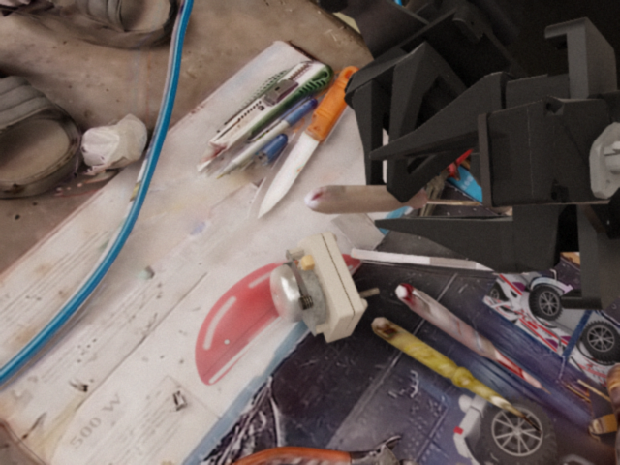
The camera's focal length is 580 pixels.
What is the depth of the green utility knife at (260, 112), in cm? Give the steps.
Actual size ≈ 3.2 cm
Opposite edges: (250, 98), (270, 127)
Size in pixels = √((270 - 250)² + (127 - 98)²) = 35 px
Depth = focal length × actual size / size in pixels = 580 × 3.2 / 35 = 53.0 cm
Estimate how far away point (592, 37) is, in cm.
20.8
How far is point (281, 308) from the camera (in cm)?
41.1
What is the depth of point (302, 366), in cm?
42.7
